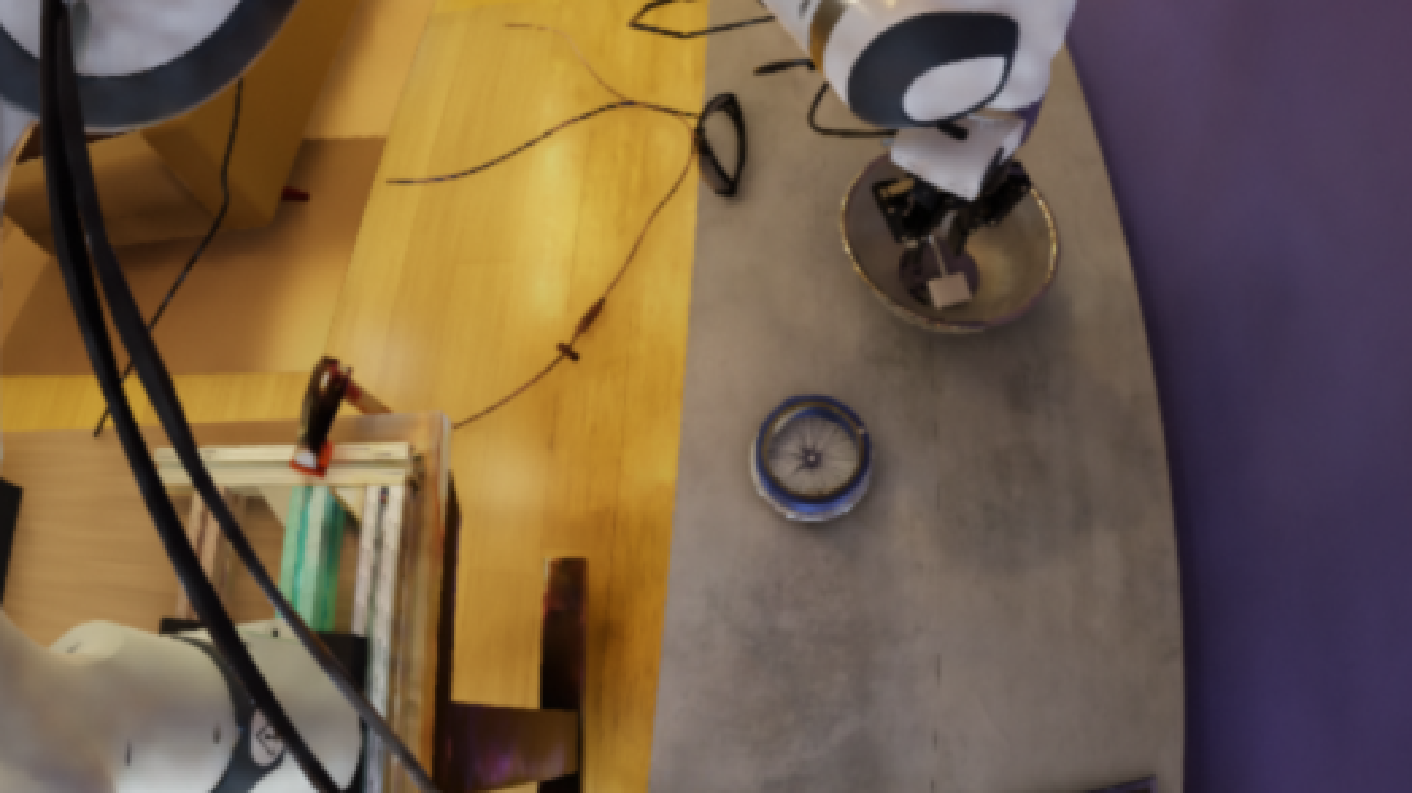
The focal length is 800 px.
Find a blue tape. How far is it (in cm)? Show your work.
Location: (840, 419)
Edges: (755, 453), (872, 453)
Span in the image = 872 − 755 = 117 px
Physical span ≈ 9.4 cm
Distance from the camera = focal length × physical span ÷ span in the image = 800 × 9.4 ÷ 117 = 64.3 cm
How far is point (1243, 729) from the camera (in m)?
0.440
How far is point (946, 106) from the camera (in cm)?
40.8
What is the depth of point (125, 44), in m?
0.139
